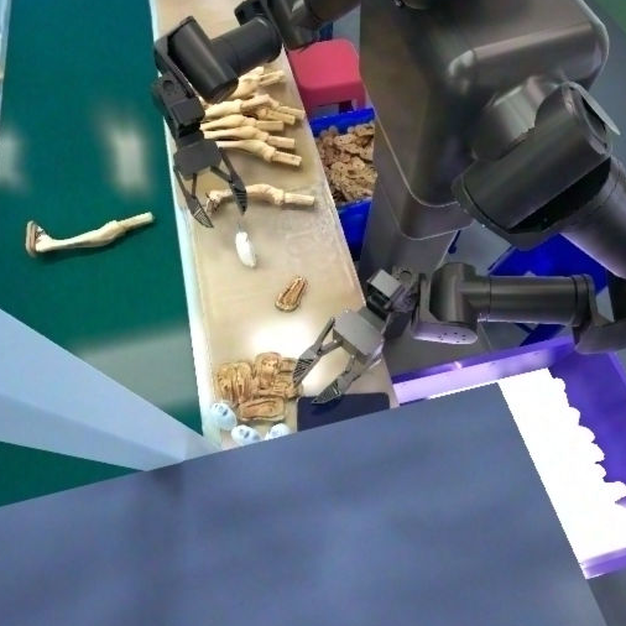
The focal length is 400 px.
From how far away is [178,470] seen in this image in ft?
1.275

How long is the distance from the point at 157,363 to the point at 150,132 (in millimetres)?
595

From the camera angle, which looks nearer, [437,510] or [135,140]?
[437,510]

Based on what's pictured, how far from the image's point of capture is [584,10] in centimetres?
42.8

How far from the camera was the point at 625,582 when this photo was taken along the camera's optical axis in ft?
3.996

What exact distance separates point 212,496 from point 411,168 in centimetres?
47.4

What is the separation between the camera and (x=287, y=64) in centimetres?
110.1

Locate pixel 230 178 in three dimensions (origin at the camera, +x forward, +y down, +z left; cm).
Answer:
(77.0, -25.0, 15.6)

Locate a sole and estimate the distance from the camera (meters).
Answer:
(228,375), 0.710 meters

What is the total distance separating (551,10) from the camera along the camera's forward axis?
43.0 cm

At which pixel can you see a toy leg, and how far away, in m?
(114,228), 0.827 m

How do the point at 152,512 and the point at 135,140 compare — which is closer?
the point at 152,512

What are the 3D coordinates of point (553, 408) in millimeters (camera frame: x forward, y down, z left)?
(943, 229, -563)

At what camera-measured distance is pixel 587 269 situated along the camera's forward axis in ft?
3.810

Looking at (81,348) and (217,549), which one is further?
(81,348)

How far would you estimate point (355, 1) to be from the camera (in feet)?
2.411

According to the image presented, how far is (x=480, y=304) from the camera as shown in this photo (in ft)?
2.107

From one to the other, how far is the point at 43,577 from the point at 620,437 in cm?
102.2

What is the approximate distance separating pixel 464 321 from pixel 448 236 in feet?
0.818
